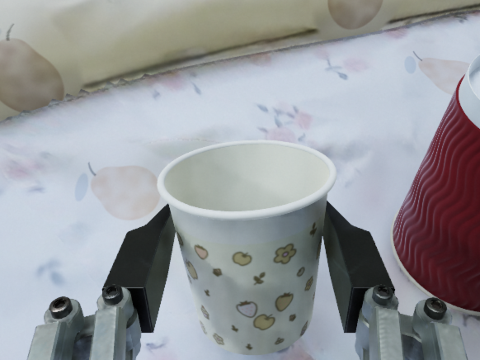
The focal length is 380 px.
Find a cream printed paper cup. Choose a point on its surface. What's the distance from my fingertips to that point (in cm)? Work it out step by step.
Where the fingertips would meet: at (248, 196), depth: about 17.0 cm
Cream printed paper cup: at (213, 198), depth: about 18.1 cm
Forward = object depth - fingertip depth = 18.1 - 17.0 = 1.1 cm
Right of the fingertips: about -1.7 cm
Down from the fingertips: about 0.2 cm
Total distance = sqrt(forward^2 + right^2 + down^2) = sqrt(1.1^2 + (-1.7)^2 + 0.2^2) = 2.0 cm
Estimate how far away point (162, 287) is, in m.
0.132
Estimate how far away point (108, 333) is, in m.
0.087
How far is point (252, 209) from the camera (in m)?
0.189
